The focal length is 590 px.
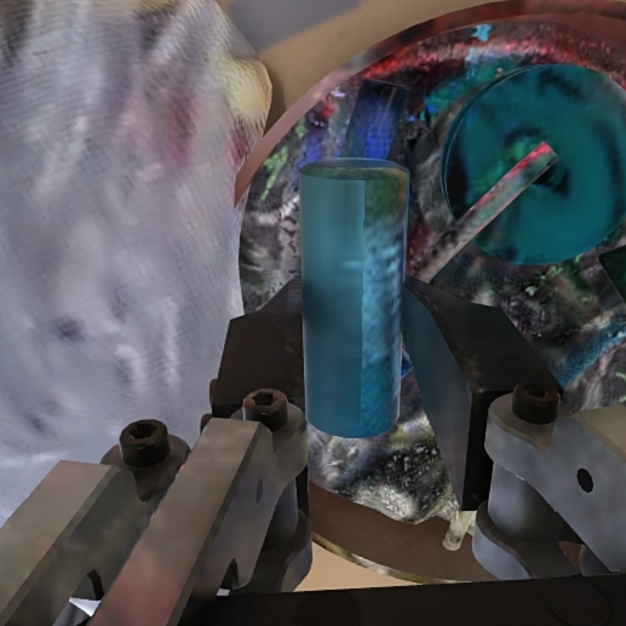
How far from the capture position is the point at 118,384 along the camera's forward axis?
0.118 m

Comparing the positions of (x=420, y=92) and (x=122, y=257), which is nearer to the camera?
(x=122, y=257)

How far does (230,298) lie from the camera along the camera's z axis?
131mm

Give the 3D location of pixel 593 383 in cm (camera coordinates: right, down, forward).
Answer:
(8.0, 2.0, 16.7)

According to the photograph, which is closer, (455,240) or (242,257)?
(455,240)

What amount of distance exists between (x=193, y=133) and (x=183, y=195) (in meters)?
0.014

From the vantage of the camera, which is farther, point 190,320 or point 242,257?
point 242,257

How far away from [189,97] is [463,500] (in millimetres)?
93

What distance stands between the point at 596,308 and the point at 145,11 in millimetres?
132

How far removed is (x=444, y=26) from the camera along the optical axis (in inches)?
4.49

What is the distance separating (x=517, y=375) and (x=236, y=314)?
70 millimetres

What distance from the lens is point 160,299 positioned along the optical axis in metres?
0.115

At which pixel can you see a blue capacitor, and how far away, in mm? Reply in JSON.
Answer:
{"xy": [371, 233], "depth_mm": 116}

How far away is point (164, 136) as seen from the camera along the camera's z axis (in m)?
0.115

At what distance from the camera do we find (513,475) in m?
0.071

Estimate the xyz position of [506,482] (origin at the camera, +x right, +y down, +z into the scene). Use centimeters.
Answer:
(2.4, 2.1, 7.3)

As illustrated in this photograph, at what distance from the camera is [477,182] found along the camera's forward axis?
125 mm

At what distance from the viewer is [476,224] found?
12.3 cm
